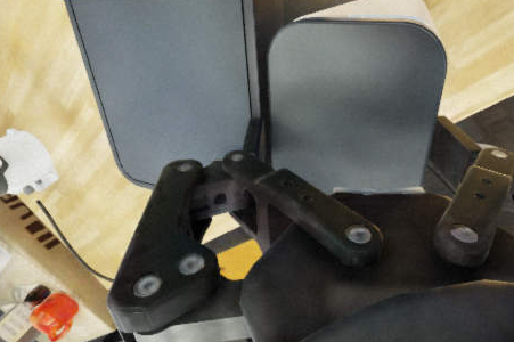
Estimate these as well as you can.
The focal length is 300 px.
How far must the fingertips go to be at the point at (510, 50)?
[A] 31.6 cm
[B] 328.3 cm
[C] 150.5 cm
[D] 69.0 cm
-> [A]
